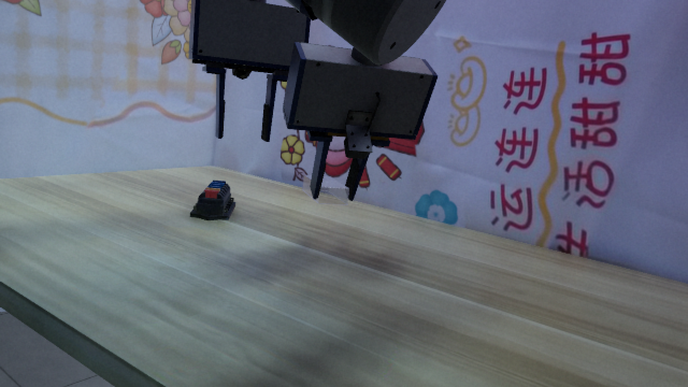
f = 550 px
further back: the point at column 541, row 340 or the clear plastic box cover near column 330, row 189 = clear plastic box cover near column 330, row 189
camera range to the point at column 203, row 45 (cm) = 70.8
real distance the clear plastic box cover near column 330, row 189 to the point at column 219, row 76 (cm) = 21.8
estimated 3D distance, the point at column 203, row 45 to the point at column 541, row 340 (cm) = 52.7
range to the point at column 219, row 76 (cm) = 73.2
